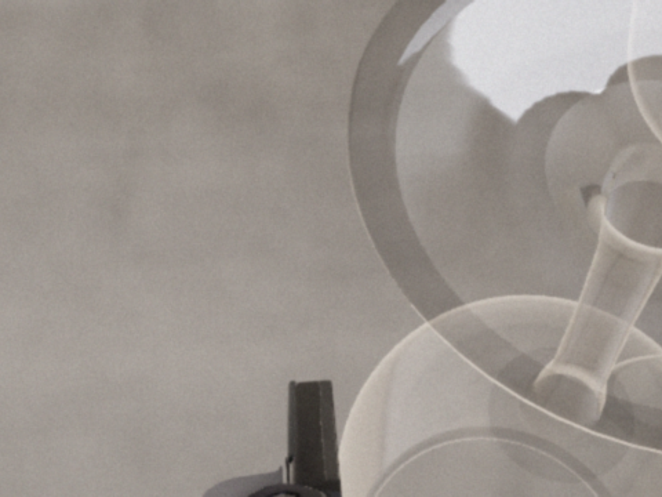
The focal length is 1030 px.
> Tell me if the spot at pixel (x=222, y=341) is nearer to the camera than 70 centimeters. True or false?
True
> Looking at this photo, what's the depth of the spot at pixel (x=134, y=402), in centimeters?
26.9 centimeters
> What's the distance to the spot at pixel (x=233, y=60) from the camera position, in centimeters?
24.1 centimeters
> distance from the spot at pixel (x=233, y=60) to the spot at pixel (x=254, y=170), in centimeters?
2.7 centimeters
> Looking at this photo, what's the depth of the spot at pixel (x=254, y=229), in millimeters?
254 millimeters
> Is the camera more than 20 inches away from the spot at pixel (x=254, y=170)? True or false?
False
